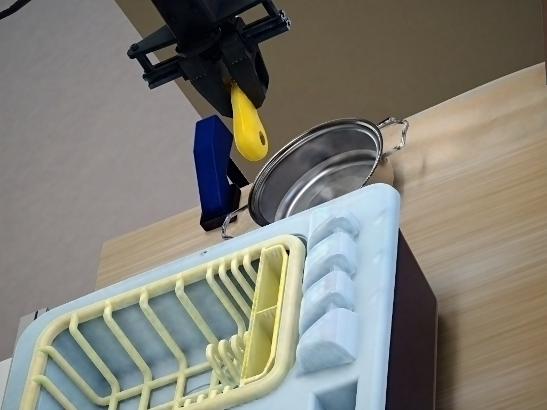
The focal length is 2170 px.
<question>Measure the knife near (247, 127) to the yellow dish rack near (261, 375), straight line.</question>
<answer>The distance is about 0.21 metres.</answer>
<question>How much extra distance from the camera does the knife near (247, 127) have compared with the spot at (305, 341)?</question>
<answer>The knife near (247, 127) is farther by 0.18 metres.</answer>
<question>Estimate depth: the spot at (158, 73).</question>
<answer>It's roughly 1.37 metres from the lens.</answer>
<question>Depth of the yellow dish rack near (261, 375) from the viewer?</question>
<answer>Depth: 1.19 metres.</answer>
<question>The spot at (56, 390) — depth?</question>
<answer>Roughly 1.31 metres from the viewpoint.</answer>
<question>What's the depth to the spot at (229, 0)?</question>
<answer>Its depth is about 1.35 metres.</answer>
